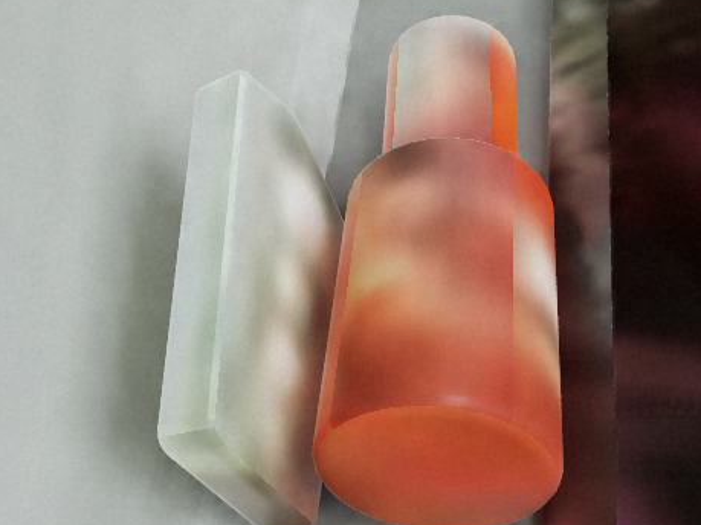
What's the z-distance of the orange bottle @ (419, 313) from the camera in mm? 143mm
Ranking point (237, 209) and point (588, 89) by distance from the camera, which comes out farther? Point (588, 89)
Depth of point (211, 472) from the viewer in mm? 139mm
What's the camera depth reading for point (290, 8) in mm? 238mm
